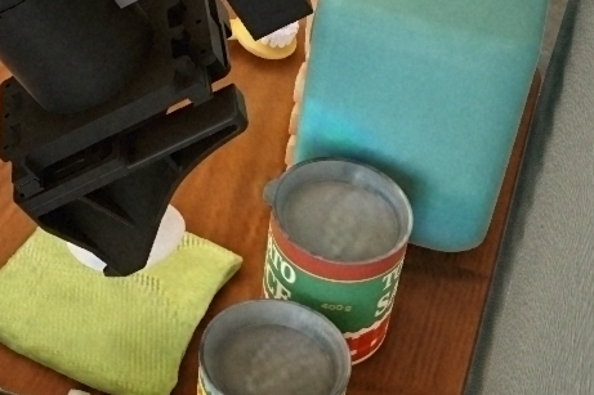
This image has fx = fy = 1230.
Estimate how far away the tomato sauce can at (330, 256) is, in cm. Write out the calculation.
Physical size ≈ 6.4 cm
Endpoints: (268, 241), (399, 274)
Size in the image = √((399 − 268)² + (274 − 241)²) = 135 px
Distance = focal length × physical size / size in the image = 1230 × 6.4 / 135 = 58.3 cm
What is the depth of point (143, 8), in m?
0.520
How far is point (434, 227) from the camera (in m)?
0.644
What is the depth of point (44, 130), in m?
0.494
